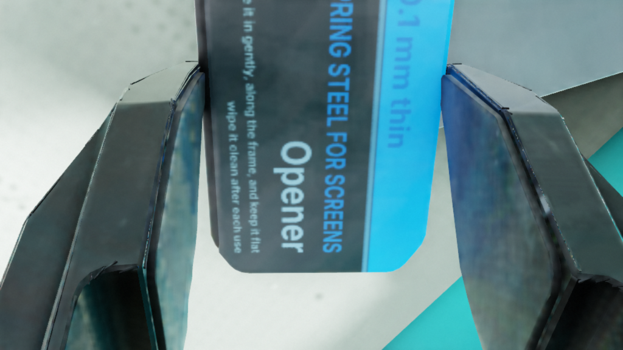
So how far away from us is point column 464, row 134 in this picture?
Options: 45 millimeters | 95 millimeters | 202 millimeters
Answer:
95 millimeters
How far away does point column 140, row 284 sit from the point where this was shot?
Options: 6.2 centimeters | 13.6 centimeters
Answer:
6.2 centimeters
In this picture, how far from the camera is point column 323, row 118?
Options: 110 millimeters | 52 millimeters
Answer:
110 millimeters
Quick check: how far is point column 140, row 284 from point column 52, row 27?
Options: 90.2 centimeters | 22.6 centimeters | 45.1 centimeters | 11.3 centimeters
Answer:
11.3 centimeters
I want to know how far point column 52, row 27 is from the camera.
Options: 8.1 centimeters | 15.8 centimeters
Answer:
15.8 centimeters
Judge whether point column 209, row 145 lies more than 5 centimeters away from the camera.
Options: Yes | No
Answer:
Yes
